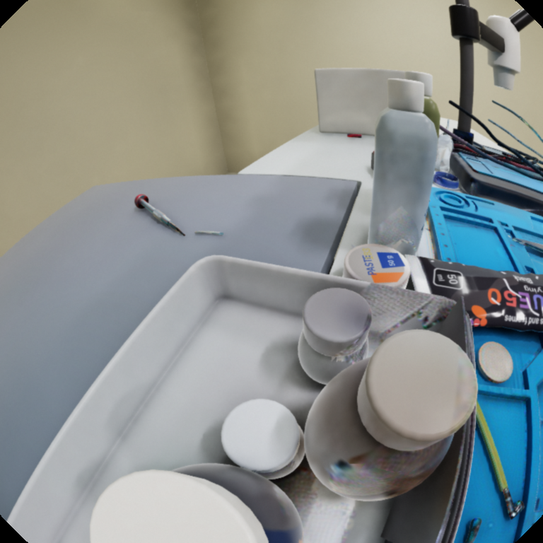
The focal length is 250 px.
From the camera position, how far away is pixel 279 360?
108 mm

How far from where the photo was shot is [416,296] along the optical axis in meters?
0.090

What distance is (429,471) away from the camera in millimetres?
34

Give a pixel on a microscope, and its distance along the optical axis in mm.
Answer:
(468, 95), 246 mm

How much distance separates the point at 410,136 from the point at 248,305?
12.3cm

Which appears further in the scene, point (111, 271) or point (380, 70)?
point (380, 70)

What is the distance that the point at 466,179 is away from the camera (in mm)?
220

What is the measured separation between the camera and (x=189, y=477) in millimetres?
31

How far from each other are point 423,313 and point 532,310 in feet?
0.249

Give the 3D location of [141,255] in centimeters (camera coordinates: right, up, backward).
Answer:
(-11.2, 1.4, -19.6)

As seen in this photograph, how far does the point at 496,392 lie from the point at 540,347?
0.175 ft

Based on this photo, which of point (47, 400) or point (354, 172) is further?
point (354, 172)

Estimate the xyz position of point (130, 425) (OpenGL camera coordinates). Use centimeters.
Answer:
(-6.3, -6.9, -8.6)

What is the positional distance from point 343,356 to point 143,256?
182 millimetres

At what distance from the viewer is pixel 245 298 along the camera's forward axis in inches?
5.31

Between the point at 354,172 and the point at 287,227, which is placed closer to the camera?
the point at 287,227

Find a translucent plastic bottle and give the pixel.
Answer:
(393,161)

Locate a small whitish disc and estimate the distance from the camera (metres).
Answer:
(494,361), 0.080 metres

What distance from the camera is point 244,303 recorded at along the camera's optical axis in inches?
5.36

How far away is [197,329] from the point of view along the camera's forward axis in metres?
0.126
